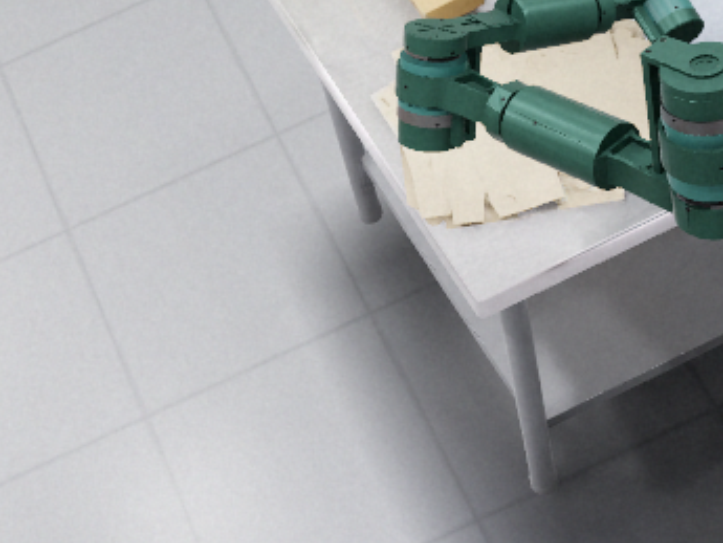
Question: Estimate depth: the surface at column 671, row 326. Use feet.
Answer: 9.5 feet

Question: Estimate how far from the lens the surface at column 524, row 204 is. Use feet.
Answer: 7.8 feet

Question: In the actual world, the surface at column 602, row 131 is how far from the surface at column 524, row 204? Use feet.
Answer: 2.0 feet

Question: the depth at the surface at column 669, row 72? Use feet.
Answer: 5.4 feet

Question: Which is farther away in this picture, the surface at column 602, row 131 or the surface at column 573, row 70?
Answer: the surface at column 573, row 70

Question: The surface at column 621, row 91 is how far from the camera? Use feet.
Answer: 8.0 feet

